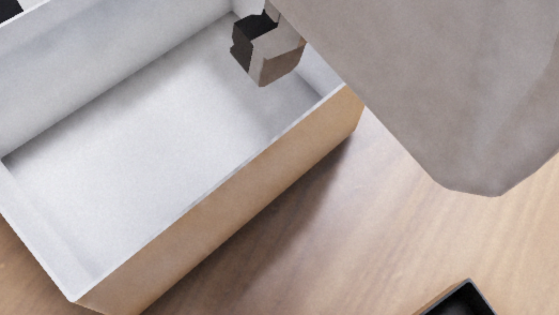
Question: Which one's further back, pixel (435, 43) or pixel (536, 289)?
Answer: pixel (536, 289)

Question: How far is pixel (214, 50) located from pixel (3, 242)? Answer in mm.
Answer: 148

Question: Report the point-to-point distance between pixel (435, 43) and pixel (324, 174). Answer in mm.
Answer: 197

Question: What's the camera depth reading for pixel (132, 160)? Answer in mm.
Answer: 267

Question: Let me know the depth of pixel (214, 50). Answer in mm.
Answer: 297

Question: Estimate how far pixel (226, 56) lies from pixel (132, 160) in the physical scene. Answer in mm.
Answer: 82

